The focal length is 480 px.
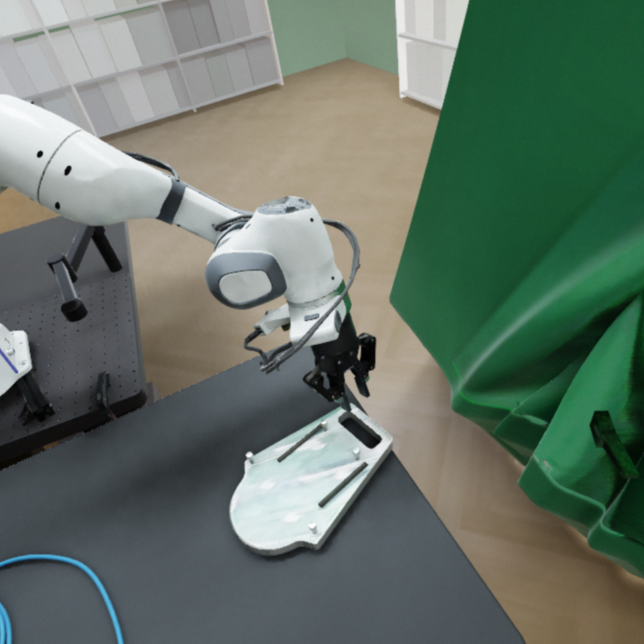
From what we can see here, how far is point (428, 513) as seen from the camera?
2.333 feet

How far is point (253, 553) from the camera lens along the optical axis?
0.71 metres

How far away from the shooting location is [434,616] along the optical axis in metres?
0.61

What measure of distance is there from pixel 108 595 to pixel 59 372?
520mm

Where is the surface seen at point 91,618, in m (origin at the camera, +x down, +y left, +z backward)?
(0.416, 0.323, -0.684)

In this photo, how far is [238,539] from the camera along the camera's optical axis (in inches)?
28.80

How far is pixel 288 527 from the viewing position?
710mm

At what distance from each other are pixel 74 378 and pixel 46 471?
0.21 m

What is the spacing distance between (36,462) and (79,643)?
35.8 cm

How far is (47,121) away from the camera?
573 mm

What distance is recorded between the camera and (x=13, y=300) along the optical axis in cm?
131.4

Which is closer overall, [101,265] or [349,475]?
[349,475]

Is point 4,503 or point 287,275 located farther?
point 4,503

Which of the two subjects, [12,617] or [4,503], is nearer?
[12,617]

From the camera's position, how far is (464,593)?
627 millimetres

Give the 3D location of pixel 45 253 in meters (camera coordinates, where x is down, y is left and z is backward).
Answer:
(-0.209, 0.848, -1.481)

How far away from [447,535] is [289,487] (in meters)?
0.25
